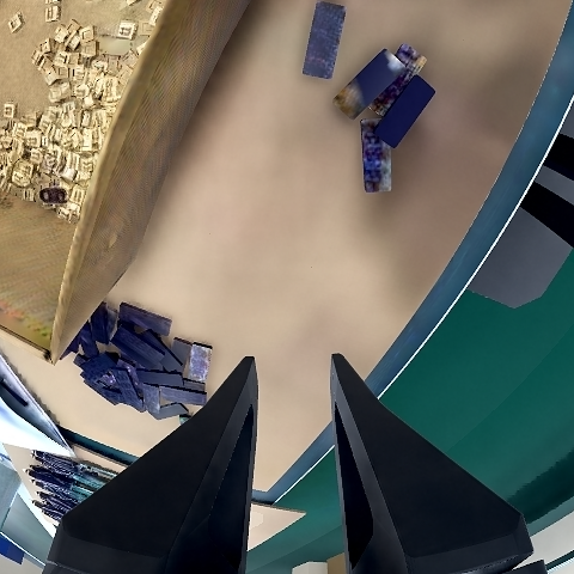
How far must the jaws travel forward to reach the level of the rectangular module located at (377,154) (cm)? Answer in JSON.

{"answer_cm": 4.7}

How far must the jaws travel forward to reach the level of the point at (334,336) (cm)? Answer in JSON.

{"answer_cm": 5.2}

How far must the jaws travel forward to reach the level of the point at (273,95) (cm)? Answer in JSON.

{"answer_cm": 5.0}

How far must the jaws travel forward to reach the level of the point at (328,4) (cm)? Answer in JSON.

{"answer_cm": 4.6}

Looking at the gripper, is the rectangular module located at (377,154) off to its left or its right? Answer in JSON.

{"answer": "right"}

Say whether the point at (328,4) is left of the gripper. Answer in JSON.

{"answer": false}

